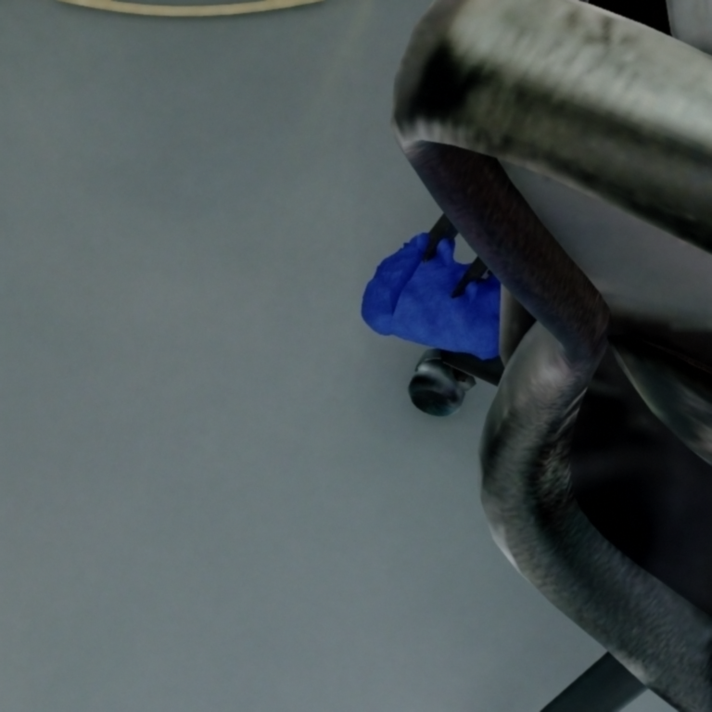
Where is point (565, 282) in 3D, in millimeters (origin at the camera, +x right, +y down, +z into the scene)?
(95, -33, 876)

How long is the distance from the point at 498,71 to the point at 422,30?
46 millimetres

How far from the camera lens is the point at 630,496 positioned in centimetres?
110.9

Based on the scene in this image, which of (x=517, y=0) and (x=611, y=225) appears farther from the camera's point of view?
(x=611, y=225)

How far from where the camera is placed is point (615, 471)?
3.625 feet

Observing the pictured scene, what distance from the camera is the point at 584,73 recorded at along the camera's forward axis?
0.618 metres

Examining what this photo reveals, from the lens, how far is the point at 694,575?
112.0 centimetres

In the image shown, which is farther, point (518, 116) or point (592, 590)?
point (592, 590)

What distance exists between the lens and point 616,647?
1.131 meters

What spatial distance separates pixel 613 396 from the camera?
1.067 meters

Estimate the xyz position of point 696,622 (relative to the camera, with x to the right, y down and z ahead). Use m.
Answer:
(0.199, 0.155, 1.127)

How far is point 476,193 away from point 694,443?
310mm

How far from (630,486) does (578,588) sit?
2.78 inches

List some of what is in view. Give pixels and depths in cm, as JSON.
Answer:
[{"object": "gold wire chair", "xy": [132, 7], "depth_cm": 198.9}]

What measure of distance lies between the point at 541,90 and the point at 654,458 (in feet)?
1.635

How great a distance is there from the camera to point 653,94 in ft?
2.005

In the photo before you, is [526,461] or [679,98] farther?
[526,461]

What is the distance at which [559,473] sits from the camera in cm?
111.1
